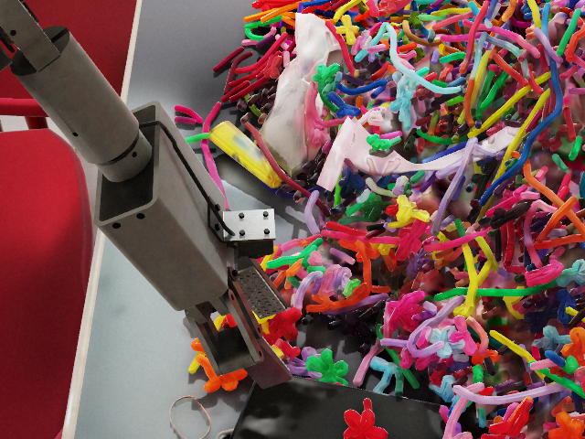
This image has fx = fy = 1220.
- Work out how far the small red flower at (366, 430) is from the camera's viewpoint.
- 94.3 centimeters.
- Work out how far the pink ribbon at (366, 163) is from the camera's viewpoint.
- 112.3 centimeters.
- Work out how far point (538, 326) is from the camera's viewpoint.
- 101.5 centimeters.
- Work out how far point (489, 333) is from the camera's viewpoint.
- 103.4 centimeters.
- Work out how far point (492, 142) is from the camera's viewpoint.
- 114.1 centimeters.
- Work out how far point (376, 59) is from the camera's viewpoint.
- 126.7 centimeters.
